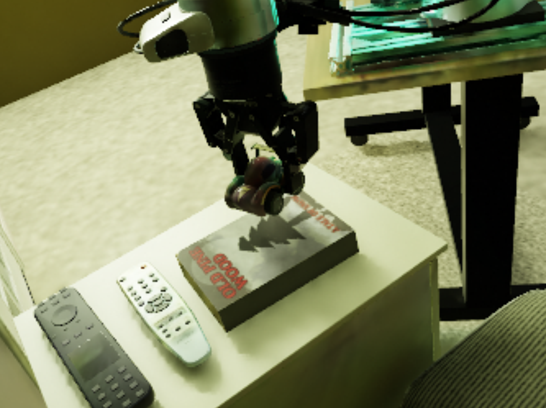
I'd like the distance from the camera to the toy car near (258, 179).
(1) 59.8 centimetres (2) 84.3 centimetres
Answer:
(1) 59.8 centimetres
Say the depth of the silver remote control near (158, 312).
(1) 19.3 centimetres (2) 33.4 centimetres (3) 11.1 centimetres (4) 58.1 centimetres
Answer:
(4) 58.1 centimetres
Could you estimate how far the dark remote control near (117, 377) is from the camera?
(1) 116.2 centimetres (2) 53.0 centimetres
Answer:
(2) 53.0 centimetres
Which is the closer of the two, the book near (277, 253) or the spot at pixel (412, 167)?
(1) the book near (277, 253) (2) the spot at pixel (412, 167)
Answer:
(1) the book near (277, 253)
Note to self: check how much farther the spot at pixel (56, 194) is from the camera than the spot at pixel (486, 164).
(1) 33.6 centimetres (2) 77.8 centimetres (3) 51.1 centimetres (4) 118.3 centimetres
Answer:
(4) 118.3 centimetres
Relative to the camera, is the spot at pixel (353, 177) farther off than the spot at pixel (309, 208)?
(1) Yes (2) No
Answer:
(1) Yes
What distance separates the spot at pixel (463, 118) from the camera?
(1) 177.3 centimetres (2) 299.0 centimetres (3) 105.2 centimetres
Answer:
(3) 105.2 centimetres
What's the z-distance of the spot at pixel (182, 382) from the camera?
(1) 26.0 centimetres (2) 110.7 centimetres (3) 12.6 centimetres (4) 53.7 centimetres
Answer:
(4) 53.7 centimetres
